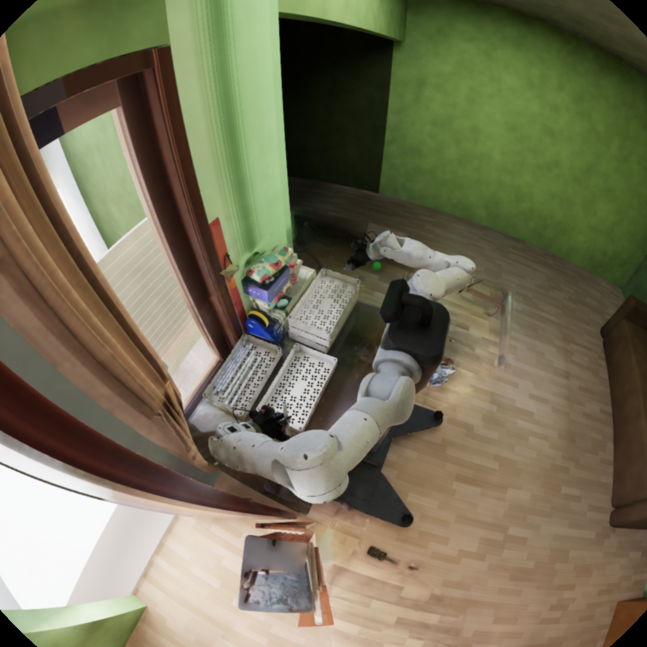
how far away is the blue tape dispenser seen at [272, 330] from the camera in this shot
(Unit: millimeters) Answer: 1379
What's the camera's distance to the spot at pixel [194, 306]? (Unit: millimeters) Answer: 1098
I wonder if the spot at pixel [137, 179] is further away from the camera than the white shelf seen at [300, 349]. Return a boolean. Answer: False
